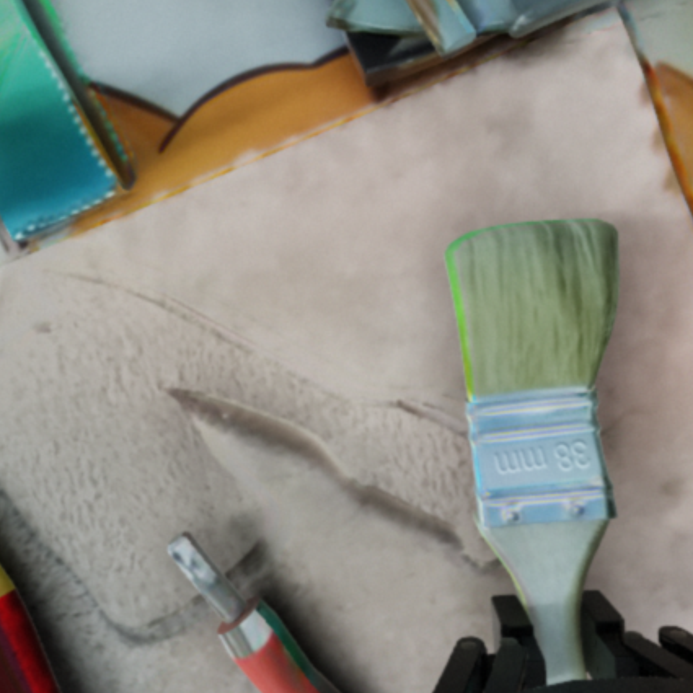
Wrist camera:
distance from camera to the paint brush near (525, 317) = 164mm
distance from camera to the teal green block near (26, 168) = 201mm
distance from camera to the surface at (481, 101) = 196mm
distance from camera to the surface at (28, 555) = 208mm
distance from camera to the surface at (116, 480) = 205mm
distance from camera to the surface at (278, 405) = 202mm
